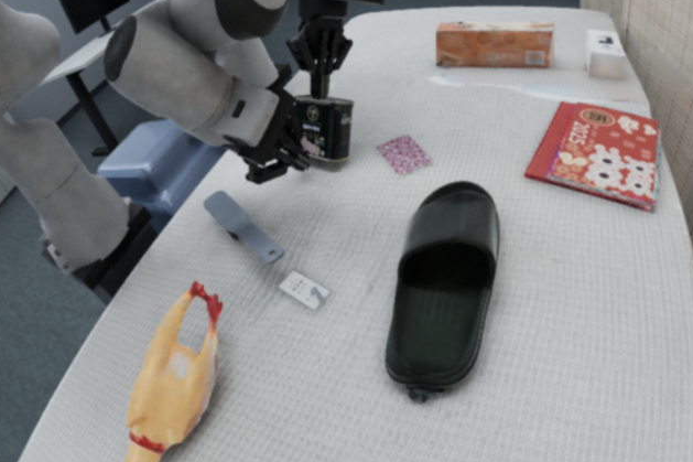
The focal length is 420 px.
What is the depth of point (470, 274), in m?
0.436
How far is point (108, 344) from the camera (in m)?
0.487
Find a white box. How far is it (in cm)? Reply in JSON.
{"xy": [607, 44], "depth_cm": 67.2}
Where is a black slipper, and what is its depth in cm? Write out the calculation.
Pixel: (431, 257)
Edges: (397, 282), (490, 300)
Size in pixels = √((490 − 397)² + (300 − 282)²) = 95 px
Physical size ≈ 9.8 cm
Depth = focal length × physical size ÷ size in pixels = 420 × 9.8 ÷ 95 = 43.3 cm
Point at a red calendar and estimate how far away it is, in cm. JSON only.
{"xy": [619, 163], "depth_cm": 50.3}
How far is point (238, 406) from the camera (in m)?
0.398
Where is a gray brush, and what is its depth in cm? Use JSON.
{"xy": [223, 206], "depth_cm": 58.7}
